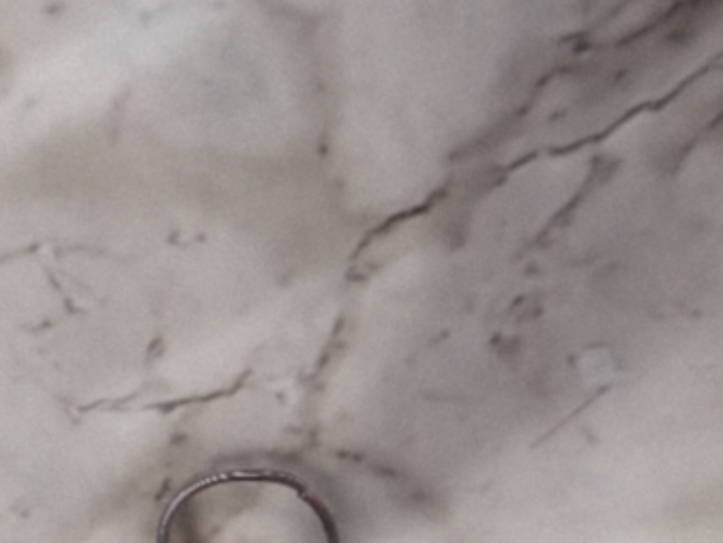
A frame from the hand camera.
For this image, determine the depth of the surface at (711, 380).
about 11.2 cm

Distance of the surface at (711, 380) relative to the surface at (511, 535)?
about 4.2 cm

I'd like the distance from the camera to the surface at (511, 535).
about 12.4 cm

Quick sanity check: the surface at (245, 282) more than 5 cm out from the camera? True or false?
true

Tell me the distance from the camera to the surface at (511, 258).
about 10.6 cm

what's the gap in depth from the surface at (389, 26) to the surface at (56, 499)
about 3.0 cm

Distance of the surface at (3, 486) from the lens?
about 12.5 cm

